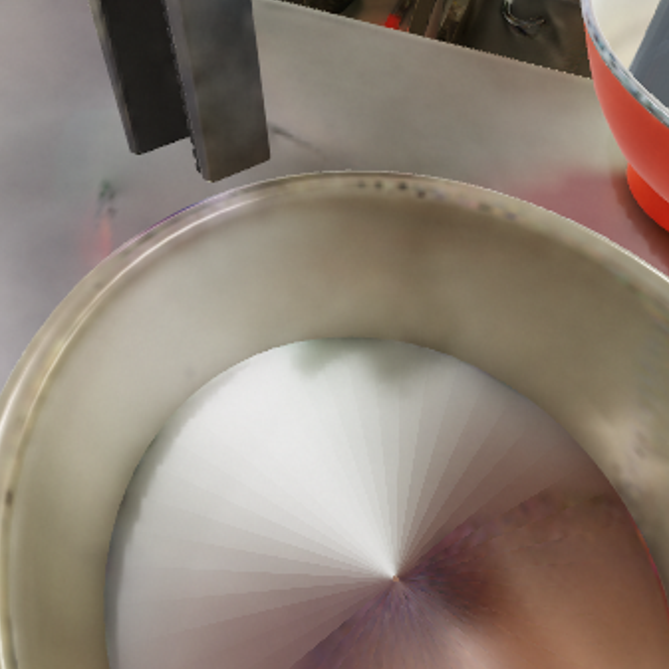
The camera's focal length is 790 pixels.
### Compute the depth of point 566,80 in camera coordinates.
18.3 inches

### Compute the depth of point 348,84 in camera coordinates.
16.7 inches

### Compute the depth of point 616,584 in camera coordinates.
10.5 inches

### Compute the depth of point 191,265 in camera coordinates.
9.6 inches

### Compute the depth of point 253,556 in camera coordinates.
9.6 inches

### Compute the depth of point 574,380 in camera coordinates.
11.4 inches

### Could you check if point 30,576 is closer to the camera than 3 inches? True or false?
false

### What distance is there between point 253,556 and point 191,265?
3.5 inches

